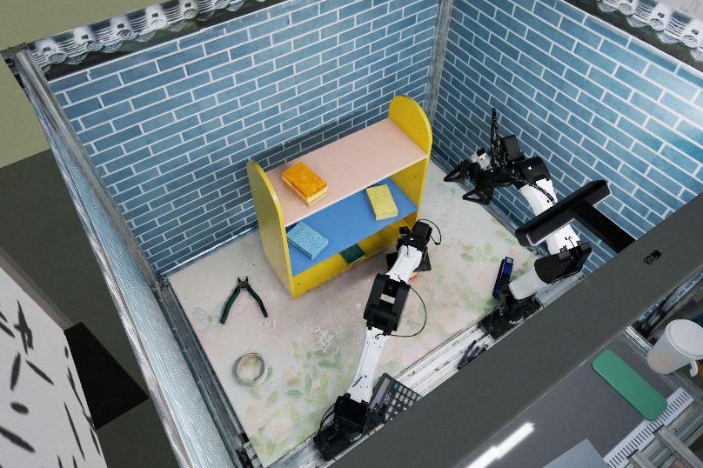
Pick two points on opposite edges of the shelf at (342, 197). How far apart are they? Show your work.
Physical span ≈ 56.7 cm
Endpoints: (261, 234), (428, 160)
Span in pixels = √((428 − 261)² + (234 − 160)²) = 183 px
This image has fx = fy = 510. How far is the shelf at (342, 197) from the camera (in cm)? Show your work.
Depth = focal length × physical span / span in pixels = 510 × 56.7 / 183 = 158.0 cm
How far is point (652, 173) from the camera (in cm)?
130.4
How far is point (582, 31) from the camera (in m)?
1.290
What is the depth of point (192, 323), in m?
1.618
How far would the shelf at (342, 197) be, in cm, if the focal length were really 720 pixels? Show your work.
Depth = focal length × physical span / span in pixels = 720 × 56.7 / 183 = 223.1 cm
